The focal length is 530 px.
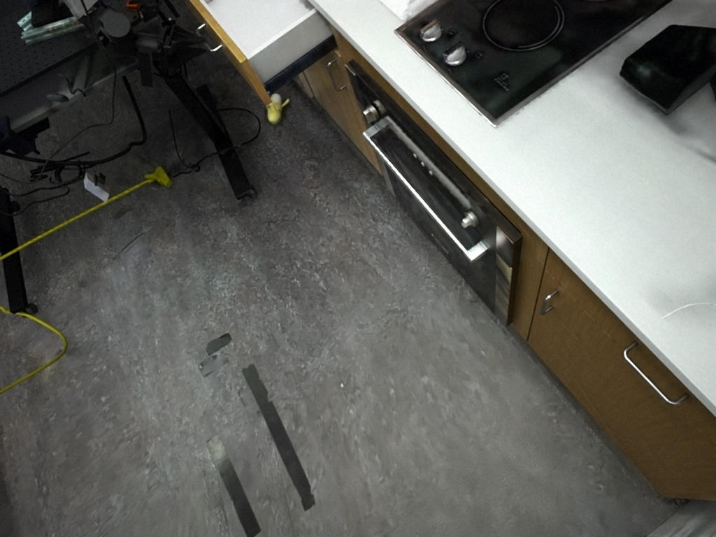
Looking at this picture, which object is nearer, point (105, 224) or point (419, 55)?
point (419, 55)

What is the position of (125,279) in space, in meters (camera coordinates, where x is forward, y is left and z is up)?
(2.068, 0.908, -0.042)

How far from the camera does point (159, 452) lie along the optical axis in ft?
5.814

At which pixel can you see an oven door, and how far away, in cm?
[498, 292], 132.2 cm

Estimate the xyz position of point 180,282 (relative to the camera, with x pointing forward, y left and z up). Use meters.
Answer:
(2.002, 0.671, -0.054)

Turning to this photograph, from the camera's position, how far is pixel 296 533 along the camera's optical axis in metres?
1.578

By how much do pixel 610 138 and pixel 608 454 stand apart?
0.985 m

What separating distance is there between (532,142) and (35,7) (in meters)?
1.448

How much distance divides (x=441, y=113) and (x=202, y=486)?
4.550 ft

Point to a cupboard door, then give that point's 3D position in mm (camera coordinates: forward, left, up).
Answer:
(625, 402), at (1085, -548, -275)

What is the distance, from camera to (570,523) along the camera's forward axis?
4.683 feet

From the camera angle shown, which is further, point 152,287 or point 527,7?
point 152,287

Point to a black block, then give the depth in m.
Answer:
(661,84), 0.808 m

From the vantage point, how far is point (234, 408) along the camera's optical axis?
1768 millimetres

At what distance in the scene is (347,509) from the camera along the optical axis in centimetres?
157.0

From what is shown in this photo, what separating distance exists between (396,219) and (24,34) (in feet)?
4.109

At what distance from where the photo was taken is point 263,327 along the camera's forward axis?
72.98 inches

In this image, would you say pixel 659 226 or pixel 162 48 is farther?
pixel 162 48

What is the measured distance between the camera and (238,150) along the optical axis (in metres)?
2.177

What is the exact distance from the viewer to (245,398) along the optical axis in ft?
5.817
